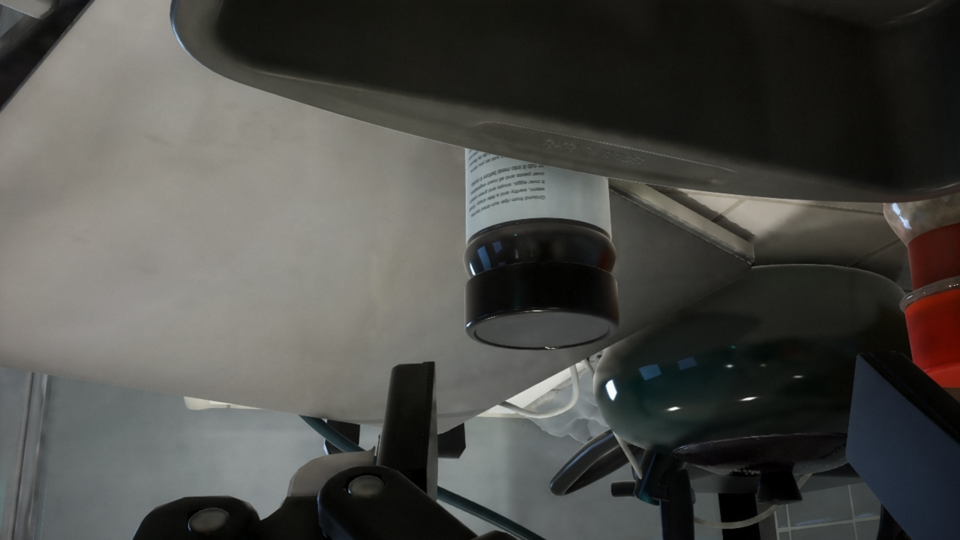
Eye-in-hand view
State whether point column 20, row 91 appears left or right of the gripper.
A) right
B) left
B) left
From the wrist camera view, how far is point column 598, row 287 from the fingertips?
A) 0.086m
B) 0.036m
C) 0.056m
A) 0.086m
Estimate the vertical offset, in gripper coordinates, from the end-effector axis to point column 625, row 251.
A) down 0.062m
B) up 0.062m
A) down 0.062m
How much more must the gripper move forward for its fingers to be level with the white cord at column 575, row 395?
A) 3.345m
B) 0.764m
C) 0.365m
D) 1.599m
C) 0.365m
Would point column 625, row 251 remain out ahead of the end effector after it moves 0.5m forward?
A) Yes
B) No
B) No
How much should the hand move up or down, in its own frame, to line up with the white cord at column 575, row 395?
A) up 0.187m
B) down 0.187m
B) down 0.187m
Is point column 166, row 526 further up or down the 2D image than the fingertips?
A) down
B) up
A) down
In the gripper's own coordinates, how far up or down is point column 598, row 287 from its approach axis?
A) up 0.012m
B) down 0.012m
B) down 0.012m
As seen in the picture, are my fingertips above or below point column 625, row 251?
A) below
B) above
A) below
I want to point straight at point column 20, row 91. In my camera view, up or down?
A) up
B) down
A) up
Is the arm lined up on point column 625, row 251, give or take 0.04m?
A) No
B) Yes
A) No
